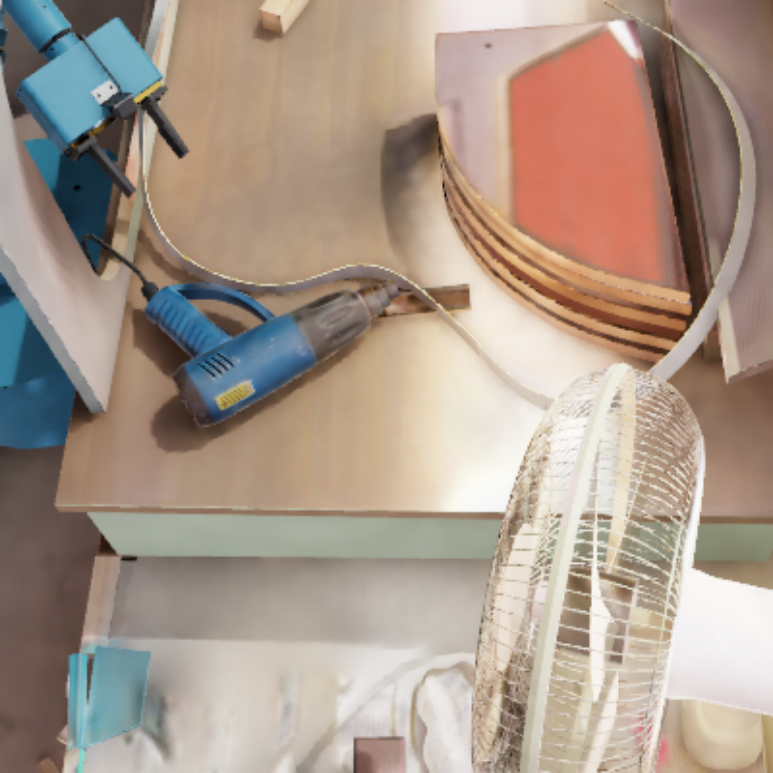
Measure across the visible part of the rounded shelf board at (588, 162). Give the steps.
Real size ≈ 21.3 cm
Edges: (464, 187), (660, 148)
Size in pixels = √((660 - 464)² + (187 - 148)²) = 200 px
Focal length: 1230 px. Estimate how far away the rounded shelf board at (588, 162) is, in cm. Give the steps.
Depth = focal length × real size / size in pixels = 1230 × 21.3 / 200 = 131.0 cm
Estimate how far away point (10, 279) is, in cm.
119.3
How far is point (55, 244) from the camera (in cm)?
127.4
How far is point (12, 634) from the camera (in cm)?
218.9
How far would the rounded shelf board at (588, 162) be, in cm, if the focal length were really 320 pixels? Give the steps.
Depth = focal length × real size / size in pixels = 320 × 21.3 / 200 = 34.1 cm
